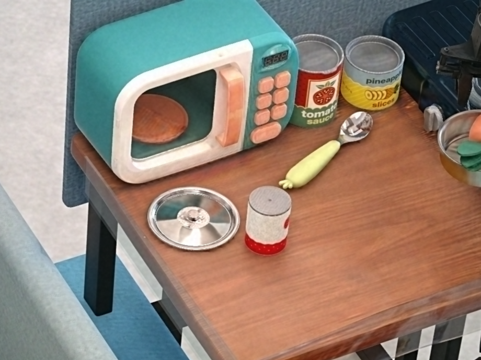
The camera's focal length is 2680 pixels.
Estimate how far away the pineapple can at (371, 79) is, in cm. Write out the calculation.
Actual span ≈ 8.6 cm
Edges: (368, 110), (377, 35)
Apparent span = √((377 - 368)² + (110 - 35)²) = 76 px
Depth = focal length · actual span / apparent span = 2680 · 8.6 / 76 = 303.3 cm
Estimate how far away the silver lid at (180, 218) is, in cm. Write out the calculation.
Actual span ≈ 9.9 cm
Edges: (146, 218), (239, 218)
Apparent span = 239 - 146 = 93 px
Depth = focal length · actual span / apparent span = 2680 · 9.9 / 93 = 285.3 cm
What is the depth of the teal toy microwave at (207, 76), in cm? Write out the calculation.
Actual span ≈ 25.0 cm
Edges: (74, 119), (296, 48)
Apparent span = √((296 - 74)² + (119 - 48)²) = 233 px
Depth = focal length · actual span / apparent span = 2680 · 25.0 / 233 = 287.6 cm
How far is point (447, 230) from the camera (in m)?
2.856
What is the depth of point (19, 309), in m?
2.667
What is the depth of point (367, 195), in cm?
288.9
